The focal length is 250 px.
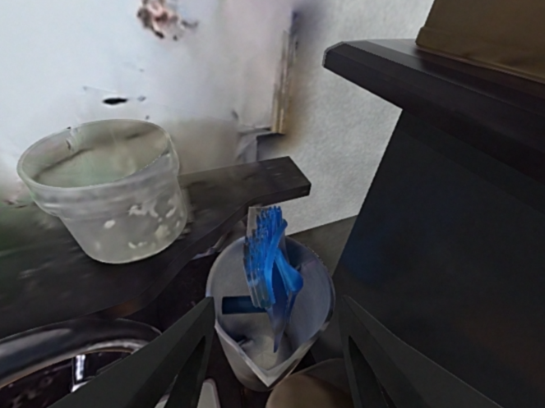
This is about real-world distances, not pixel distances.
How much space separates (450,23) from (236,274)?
22.1 cm

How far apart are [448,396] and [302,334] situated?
21.9 centimetres

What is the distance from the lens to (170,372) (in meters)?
0.070

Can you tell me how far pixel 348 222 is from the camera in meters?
0.510

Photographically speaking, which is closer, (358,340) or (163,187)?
(358,340)

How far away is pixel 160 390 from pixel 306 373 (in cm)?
12.3

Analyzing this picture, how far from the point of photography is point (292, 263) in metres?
0.230

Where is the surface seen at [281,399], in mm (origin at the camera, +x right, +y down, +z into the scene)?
(6, 135, 182)

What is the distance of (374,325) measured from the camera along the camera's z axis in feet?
0.261

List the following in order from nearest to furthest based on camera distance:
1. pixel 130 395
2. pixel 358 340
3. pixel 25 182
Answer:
pixel 130 395 → pixel 358 340 → pixel 25 182

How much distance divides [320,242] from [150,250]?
0.388m

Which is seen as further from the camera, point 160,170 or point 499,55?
point 160,170

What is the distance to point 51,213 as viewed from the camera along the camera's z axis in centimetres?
14.4

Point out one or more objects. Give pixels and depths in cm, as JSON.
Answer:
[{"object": "translucent plastic container", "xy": [117, 182], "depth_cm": 13.9}, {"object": "blue brush", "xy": [260, 261], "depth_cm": 11.7}]

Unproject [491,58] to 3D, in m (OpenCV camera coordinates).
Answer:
(0.086, -0.058, 0.095)

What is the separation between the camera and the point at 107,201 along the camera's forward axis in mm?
143

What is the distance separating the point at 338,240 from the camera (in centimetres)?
54.5

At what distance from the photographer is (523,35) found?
3.39 inches
